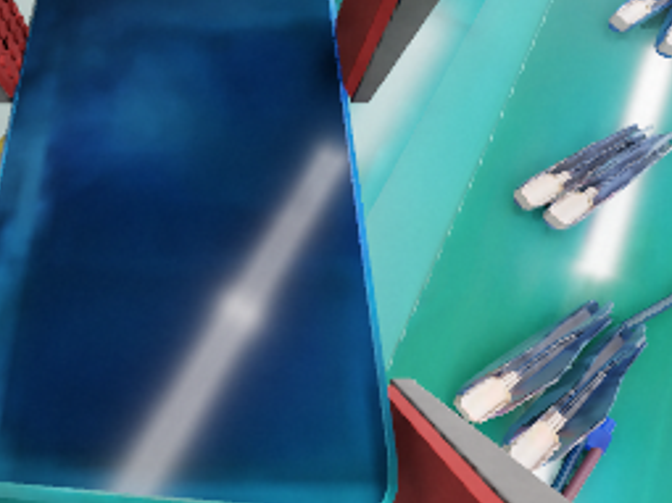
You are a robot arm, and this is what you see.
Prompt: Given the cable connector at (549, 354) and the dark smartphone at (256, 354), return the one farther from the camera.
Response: cable connector

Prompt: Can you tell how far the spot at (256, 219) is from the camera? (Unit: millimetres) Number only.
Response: 96

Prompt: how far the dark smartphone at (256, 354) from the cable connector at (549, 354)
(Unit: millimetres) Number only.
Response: 324

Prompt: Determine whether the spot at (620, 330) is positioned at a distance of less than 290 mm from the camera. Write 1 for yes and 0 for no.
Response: 0

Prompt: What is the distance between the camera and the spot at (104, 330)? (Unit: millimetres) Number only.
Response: 80

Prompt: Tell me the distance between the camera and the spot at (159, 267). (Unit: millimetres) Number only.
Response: 87

